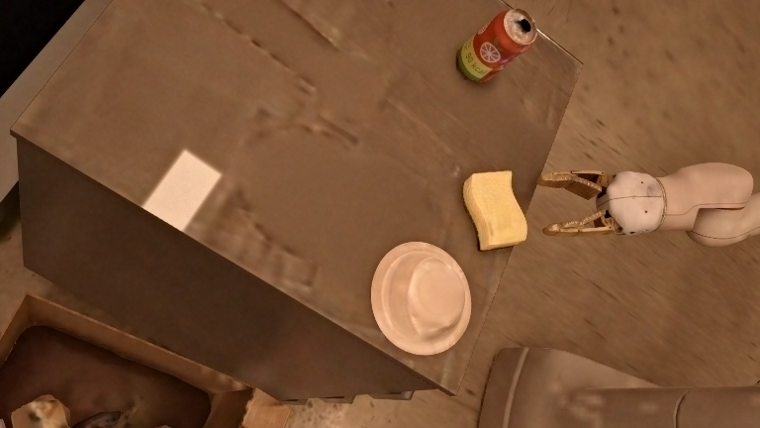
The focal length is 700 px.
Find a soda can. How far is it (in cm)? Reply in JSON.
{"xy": [502, 37], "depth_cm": 96.9}
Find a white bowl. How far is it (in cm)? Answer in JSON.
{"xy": [426, 292], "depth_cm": 88.9}
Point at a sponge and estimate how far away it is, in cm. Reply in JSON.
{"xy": [491, 216], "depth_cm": 98.6}
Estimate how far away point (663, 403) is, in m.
1.397
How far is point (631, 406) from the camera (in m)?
1.468
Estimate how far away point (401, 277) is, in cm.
89.7
